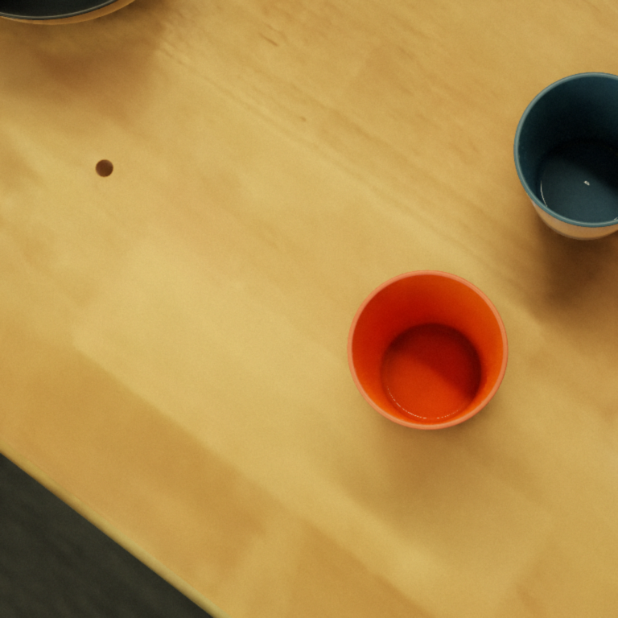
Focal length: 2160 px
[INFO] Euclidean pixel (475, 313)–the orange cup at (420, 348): 6 cm.
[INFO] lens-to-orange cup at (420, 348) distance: 112 cm.
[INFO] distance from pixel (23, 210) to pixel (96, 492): 16 cm.
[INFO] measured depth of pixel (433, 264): 113 cm.
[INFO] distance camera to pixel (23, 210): 115 cm.
